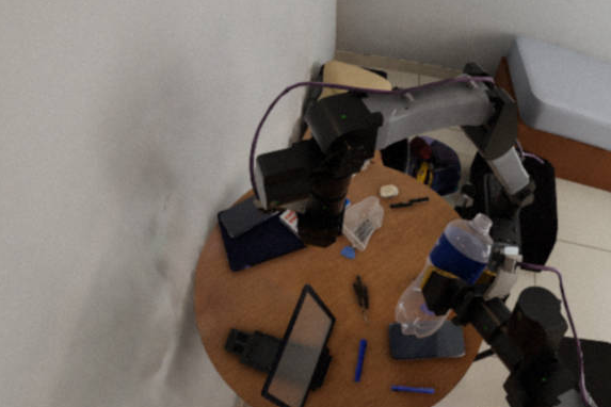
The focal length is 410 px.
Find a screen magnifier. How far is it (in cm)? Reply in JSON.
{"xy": [301, 359], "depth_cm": 64.2}
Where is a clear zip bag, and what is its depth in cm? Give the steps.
Pixel: (363, 228)
Edges: (347, 209), (375, 228)
Size in the image = sqrt((375 - 347)^2 + (228 - 209)^2) = 34 px
True size: about 7.0 cm
Distance from the camera = focal length * true size / size in the image = 410 * 7.0 / 34 = 84.4 cm
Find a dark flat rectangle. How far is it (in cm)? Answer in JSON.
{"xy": [269, 241], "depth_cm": 83.1}
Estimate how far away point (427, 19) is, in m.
1.988
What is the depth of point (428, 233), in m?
0.846
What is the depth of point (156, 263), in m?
0.647
